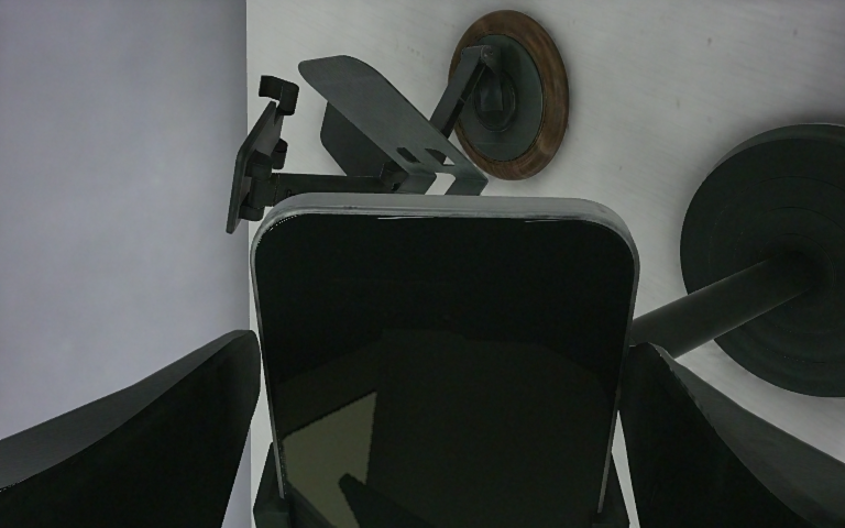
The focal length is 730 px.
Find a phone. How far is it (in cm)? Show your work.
Location: (418, 413)
Edges: (261, 360), (626, 360)
Apparent size = 626 - 261 = 365 px
True size ~ 7.1 cm
Depth = focal length * true size / apparent size = 730 * 7.1 / 365 = 14.2 cm
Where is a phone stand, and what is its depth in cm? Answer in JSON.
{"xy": [508, 68], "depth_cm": 40.3}
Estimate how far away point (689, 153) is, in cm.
33.7
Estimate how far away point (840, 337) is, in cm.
28.4
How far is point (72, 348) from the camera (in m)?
0.745
